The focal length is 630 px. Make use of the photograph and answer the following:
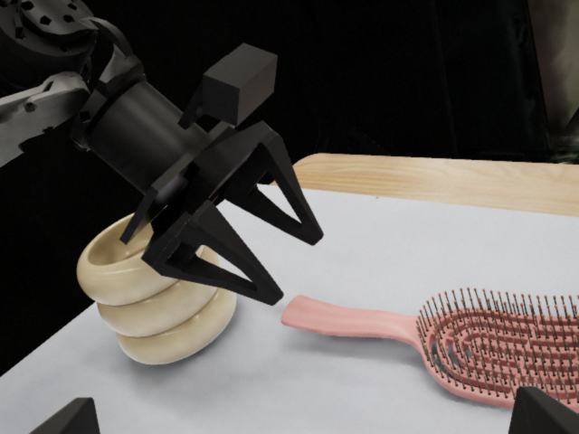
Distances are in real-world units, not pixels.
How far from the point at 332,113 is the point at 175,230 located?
1.350 metres

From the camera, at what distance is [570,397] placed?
0.334m

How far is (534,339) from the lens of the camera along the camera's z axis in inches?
14.75

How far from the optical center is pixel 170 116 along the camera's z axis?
1.292ft

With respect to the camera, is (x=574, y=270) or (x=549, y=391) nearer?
(x=549, y=391)

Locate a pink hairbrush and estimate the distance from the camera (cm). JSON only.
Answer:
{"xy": [526, 344], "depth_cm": 37.9}

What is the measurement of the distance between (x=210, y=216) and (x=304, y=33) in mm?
1313

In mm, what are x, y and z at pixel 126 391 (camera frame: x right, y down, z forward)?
(-127, 135, 491)

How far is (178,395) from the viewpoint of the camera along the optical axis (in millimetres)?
463

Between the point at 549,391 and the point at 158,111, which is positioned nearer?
the point at 549,391

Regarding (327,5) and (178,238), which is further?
(327,5)

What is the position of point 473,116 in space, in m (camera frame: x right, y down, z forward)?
(0.540, -0.296, 1.857)

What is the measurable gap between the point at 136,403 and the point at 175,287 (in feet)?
0.303

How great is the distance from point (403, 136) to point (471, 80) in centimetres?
24.9

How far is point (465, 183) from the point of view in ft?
1.990

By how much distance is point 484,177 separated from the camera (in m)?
0.602

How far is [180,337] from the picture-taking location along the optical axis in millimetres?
483

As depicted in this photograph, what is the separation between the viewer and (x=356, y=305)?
1.565 ft
